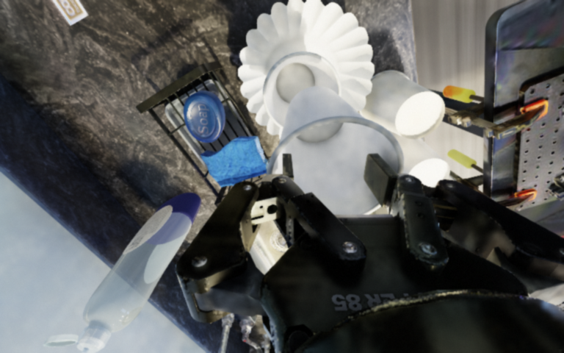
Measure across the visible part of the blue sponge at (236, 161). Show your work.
Real size ≈ 6.7 cm
Opposite edges: (228, 142), (244, 180)
Size in pixels = √((244 − 228)² + (180 − 142)²) = 41 px
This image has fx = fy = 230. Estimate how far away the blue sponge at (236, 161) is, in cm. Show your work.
Distance from the camera = focal length × real size / size in pixels = 230 × 6.7 / 41 = 37.6 cm
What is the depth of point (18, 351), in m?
0.292
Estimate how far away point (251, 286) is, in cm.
7.5
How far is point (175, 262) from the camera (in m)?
0.565
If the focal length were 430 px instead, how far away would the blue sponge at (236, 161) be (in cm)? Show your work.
Distance from the camera = focal length × real size / size in pixels = 430 × 6.7 / 41 = 70.3 cm
